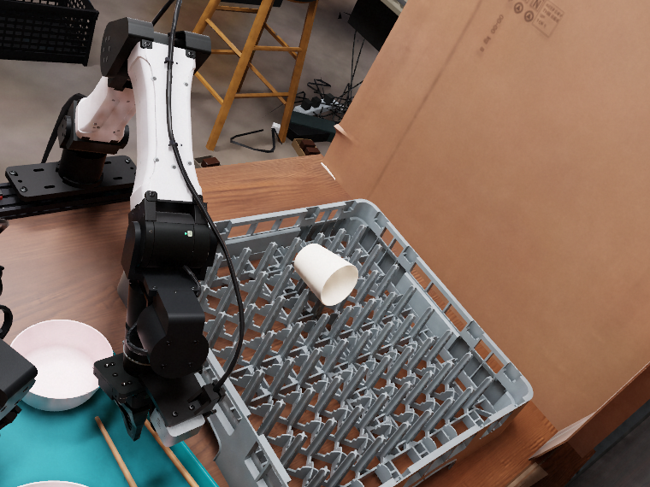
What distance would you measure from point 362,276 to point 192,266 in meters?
0.580

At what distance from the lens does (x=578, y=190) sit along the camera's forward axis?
1080 millimetres

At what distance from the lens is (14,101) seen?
8.016ft

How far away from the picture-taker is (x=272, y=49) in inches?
100.46

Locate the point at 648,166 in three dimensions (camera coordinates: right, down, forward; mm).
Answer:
(506, -121, 986)

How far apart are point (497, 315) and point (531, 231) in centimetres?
18.6

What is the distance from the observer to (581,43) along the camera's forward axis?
1.029 meters

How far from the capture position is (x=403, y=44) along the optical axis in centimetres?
128.8

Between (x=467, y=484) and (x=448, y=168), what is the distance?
22.55 inches

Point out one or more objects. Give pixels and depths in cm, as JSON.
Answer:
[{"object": "white cup", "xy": [313, 260], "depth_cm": 104.3}]

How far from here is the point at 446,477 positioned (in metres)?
1.021

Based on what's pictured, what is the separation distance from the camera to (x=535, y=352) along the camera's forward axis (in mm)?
1196

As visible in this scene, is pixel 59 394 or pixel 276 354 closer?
pixel 59 394

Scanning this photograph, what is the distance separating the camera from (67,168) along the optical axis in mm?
1075

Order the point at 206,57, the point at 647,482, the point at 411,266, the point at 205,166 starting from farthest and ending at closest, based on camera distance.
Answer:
1. the point at 205,166
2. the point at 411,266
3. the point at 206,57
4. the point at 647,482

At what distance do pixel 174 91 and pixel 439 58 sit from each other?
0.658m

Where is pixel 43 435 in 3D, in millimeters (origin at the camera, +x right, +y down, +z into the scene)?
(-331, 227, 838)

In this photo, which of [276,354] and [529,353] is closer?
[276,354]
